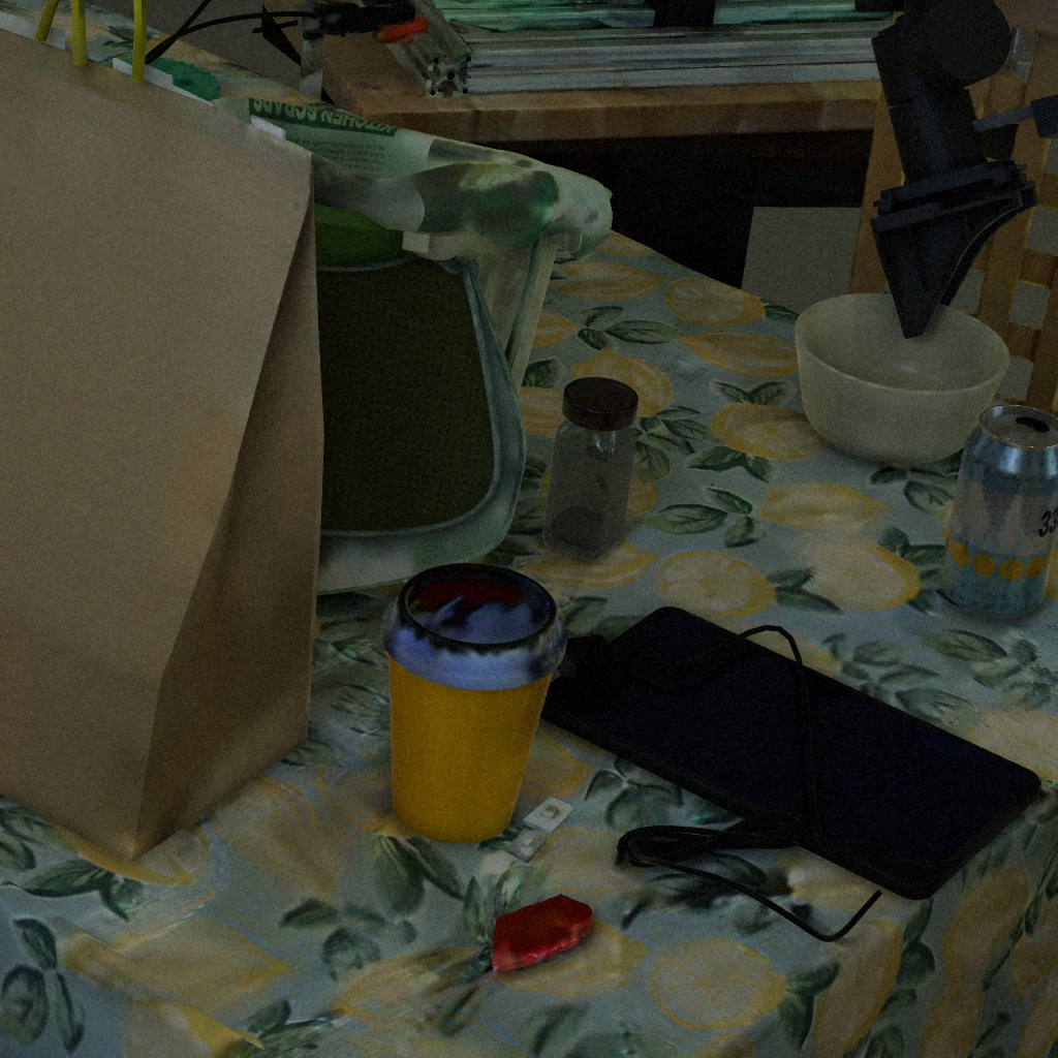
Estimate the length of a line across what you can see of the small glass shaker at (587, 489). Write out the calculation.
Real size ≈ 5.1 cm
Endpoints: (548, 484), (628, 495)
Size in pixels = √((628 - 548)² + (495 - 484)²) = 81 px
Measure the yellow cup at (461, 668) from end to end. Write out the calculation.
Real size ≈ 14.7 cm
Endpoints: (410, 829), (495, 566)
Size in pixels = √((495 - 410)² + (829 - 566)²) = 276 px
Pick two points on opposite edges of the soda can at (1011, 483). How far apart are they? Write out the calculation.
Real size ≈ 13.0 cm
Endpoints: (986, 615), (1026, 406)
Size in pixels = √((1026 - 986)² + (615 - 406)²) = 213 px
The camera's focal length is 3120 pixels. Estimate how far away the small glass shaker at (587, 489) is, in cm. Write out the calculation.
Depth = focal length · real size / size in pixels = 3120 · 5.1 / 81 = 196.4 cm
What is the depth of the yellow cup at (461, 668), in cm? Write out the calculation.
Depth = focal length · real size / size in pixels = 3120 · 14.7 / 276 = 166.2 cm
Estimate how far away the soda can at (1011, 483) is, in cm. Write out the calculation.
Depth = focal length · real size / size in pixels = 3120 · 13.0 / 213 = 190.4 cm
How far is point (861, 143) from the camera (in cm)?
268.0
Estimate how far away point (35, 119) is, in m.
1.600
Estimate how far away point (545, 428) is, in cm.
207.7
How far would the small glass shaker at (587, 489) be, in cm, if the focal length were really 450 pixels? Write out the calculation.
Depth = focal length · real size / size in pixels = 450 · 5.1 / 81 = 28.3 cm
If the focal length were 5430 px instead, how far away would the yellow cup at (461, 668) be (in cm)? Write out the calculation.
Depth = focal length · real size / size in pixels = 5430 · 14.7 / 276 = 289.2 cm
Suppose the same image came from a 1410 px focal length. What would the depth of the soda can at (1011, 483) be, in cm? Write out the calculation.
Depth = focal length · real size / size in pixels = 1410 · 13.0 / 213 = 86.1 cm
